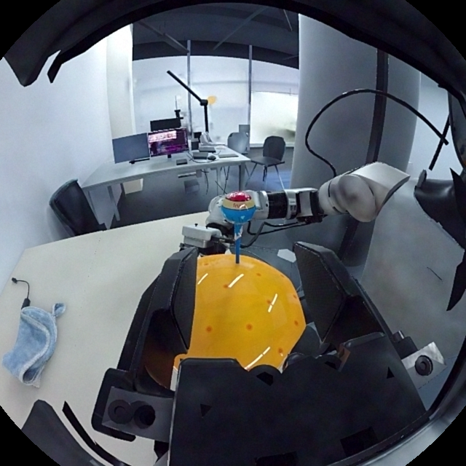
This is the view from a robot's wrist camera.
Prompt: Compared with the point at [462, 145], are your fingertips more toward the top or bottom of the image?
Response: The fingertips are closer to the bottom edge than the point at [462, 145].

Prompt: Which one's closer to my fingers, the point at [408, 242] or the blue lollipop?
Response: Weighing the point at [408, 242] against the blue lollipop, the one closer to the hand is the blue lollipop.

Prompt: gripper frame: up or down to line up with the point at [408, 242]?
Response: For pointing at the point at [408, 242], the required vertical shift in the gripper's own frame is down.

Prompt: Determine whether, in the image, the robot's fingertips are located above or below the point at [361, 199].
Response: The robot's fingertips appear below the point at [361, 199] in the image.

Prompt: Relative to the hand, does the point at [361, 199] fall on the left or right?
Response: The side of the gripper that the point at [361, 199] is on is the right.

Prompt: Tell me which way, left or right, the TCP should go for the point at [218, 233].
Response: In the photo, the point at [218, 233] is found to the left of the gripper.

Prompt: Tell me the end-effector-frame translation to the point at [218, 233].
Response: In the gripper's frame, the offset from the fingertips to the point at [218, 233] is 2.3 cm to the left, 10.6 cm down and 21.1 cm forward.

